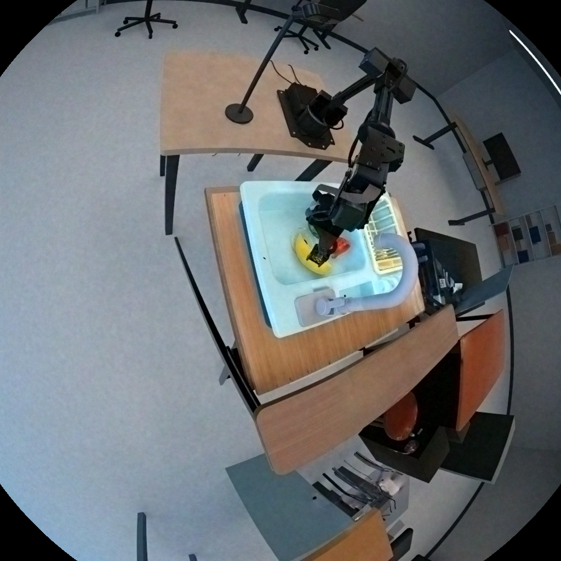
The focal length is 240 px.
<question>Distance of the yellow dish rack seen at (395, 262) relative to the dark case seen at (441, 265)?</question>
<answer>0.531 meters</answer>
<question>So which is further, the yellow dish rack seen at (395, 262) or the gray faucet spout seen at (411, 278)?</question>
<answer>the yellow dish rack</answer>
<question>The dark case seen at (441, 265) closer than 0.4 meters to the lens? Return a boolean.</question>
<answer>false</answer>
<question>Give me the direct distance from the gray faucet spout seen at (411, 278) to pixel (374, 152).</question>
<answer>0.145 meters</answer>
